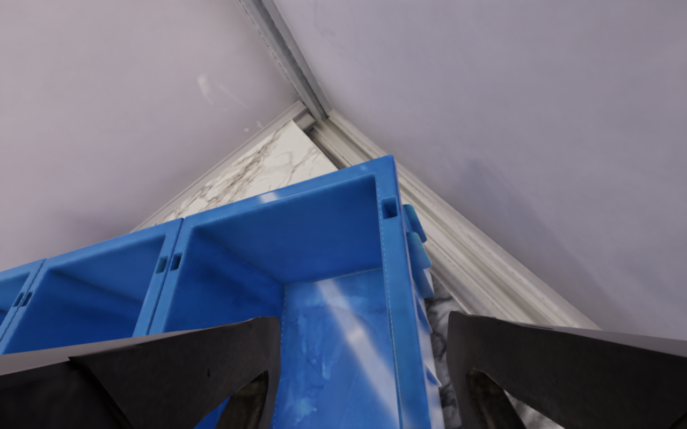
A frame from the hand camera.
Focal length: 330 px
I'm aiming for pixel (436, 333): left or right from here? right
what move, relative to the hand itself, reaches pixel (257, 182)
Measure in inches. left 4.4, then up 1.0, then forward 13.1
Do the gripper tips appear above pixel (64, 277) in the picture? no
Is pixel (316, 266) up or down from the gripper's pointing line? down
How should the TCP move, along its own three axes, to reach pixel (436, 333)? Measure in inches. right 2.4, then down 2.9, then forward 5.7
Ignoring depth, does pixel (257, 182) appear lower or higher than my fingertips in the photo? higher
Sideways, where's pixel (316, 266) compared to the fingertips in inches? left 1.1
